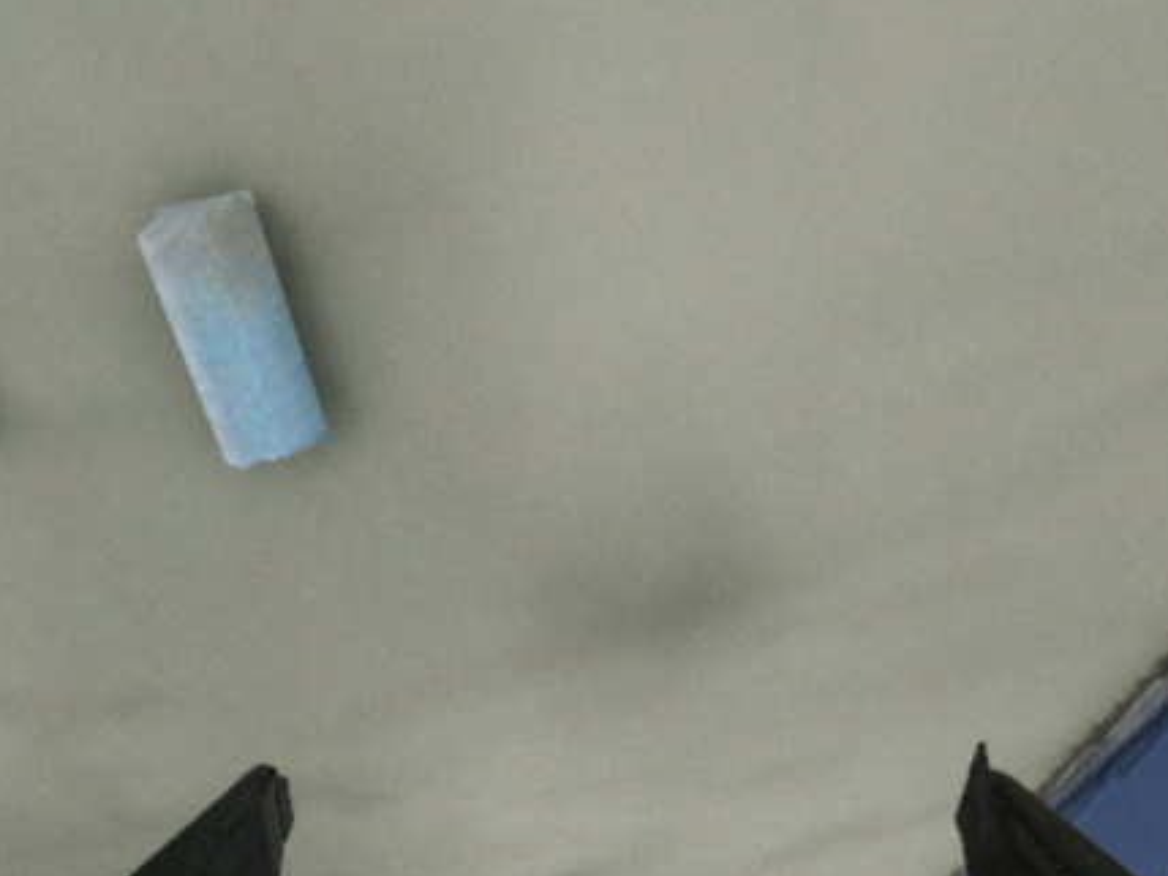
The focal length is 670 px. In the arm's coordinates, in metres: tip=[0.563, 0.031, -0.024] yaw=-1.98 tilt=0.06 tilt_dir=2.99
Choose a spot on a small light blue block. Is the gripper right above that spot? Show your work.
Small light blue block: pixel (268, 365)
Going straight down, the gripper lands at: (617, 526)
Error right in the picture ~ -0.061 m
Error up in the picture ~ 0.043 m
Picture right, in the arm's axes = (cos(yaw), sin(yaw)) = (cos(-1.98), sin(-1.98)) = (-0.398, -0.917)
Picture up, in the arm's axes = (-sin(yaw), cos(yaw)) = (0.917, -0.398)
Move = error right * picture right + error up * picture up = -0.061 * (-0.398, -0.917) + 0.043 * (0.917, -0.398) = (0.064, 0.039) m
Target = tip + move = (0.563, 0.031) + (0.064, 0.039) = (0.627, 0.070) m
Length of the move = sqrt(0.064**2 + 0.039**2) = 0.075 m
Lined up (within 0.02 m)? 0.075 >= 0.02, so no
